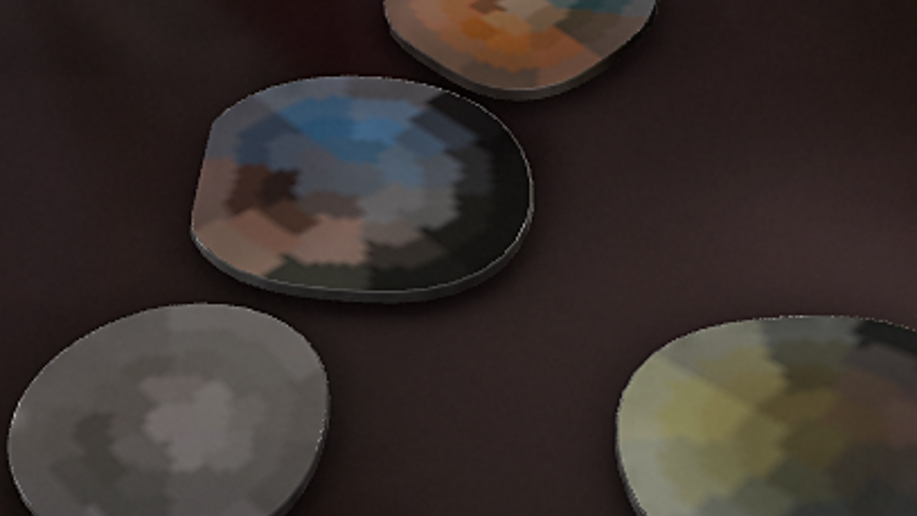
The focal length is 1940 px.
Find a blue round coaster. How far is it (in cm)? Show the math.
Position in the image: (463, 181)
Edges: (198, 189), (533, 189)
Size in the image = 533 - 198 = 335 px
True size ≈ 7.2 cm
Depth = focal length * true size / size in the image = 1940 * 7.2 / 335 = 41.7 cm
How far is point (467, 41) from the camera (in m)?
0.450
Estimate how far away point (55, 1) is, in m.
0.464
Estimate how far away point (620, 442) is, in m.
0.372
